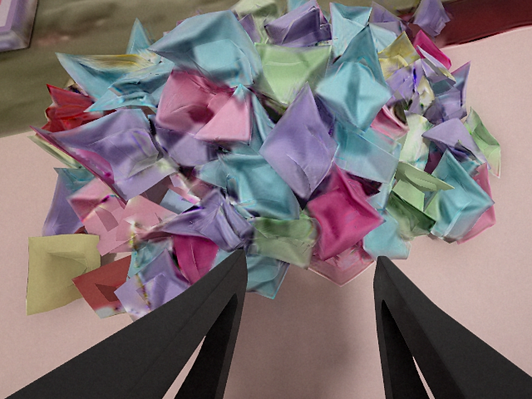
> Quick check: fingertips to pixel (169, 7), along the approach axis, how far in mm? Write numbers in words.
Three hundred forty-seven millimetres
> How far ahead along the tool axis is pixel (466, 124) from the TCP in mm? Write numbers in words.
One hundred seventy-four millimetres
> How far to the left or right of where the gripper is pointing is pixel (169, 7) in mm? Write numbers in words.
Left by one hundred eighty-five millimetres
